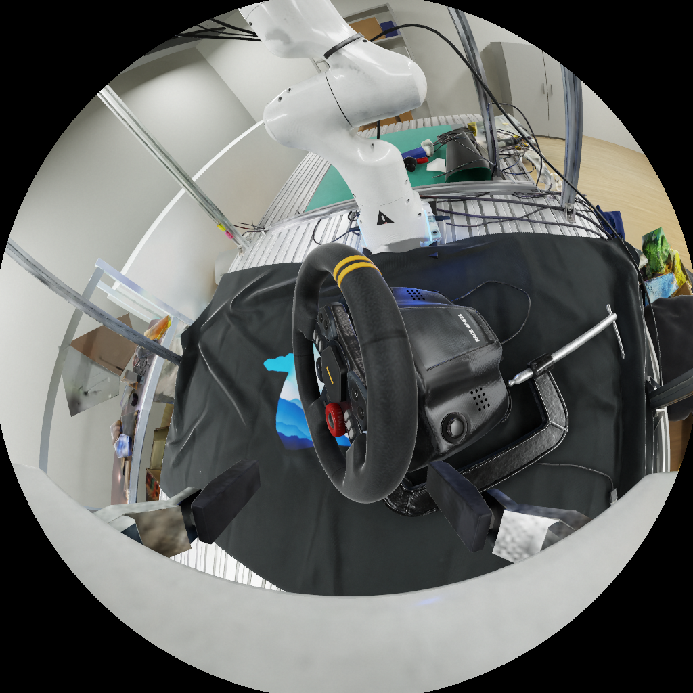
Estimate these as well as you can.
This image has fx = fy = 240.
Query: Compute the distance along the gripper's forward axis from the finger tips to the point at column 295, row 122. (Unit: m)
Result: I'd say 0.076 meters.
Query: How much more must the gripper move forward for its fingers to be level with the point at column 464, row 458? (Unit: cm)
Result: I'd say 20.7 centimeters.
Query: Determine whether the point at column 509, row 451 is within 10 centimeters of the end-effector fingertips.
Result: no
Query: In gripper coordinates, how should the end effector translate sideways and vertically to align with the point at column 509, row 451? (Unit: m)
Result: Move 0.220 meters to the right and 0.054 meters down.
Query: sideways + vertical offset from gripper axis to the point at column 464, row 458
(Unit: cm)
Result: The alignment correction needed for the point at column 464, row 458 in the tool frame is 17.6 centimeters to the right and 7.2 centimeters down.
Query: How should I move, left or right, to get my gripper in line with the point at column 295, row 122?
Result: The point at column 295, row 122? left.
